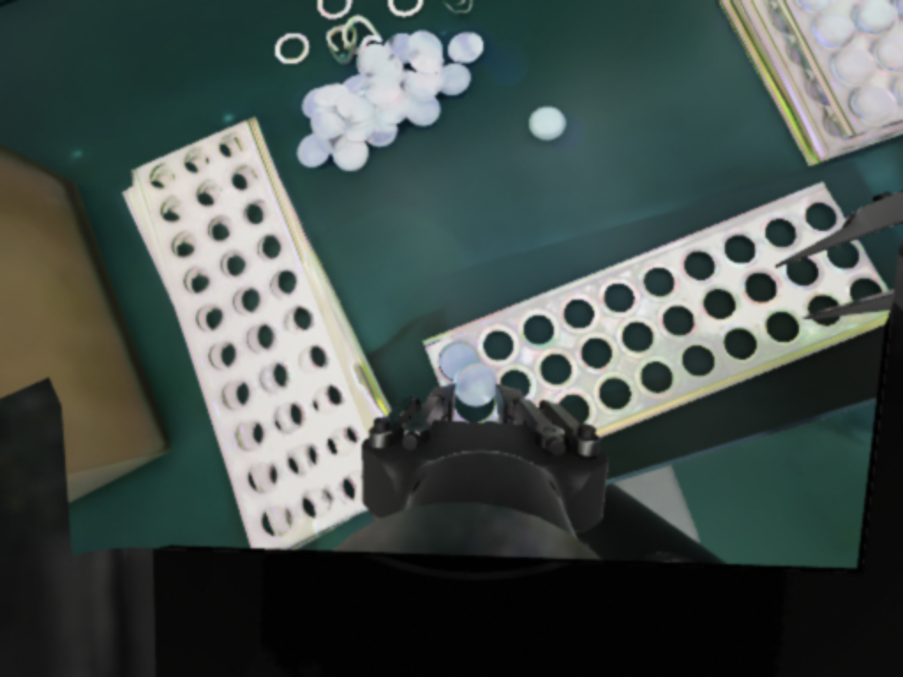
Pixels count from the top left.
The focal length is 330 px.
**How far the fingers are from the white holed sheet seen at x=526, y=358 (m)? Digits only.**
0.053

